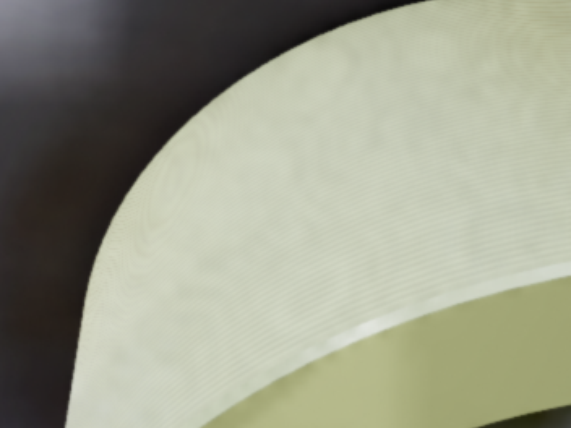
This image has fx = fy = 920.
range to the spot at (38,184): 4.2 inches
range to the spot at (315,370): 2.4 inches
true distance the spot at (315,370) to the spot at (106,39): 2.1 inches
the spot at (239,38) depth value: 3.9 inches
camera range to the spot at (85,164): 4.2 inches
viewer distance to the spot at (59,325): 4.7 inches
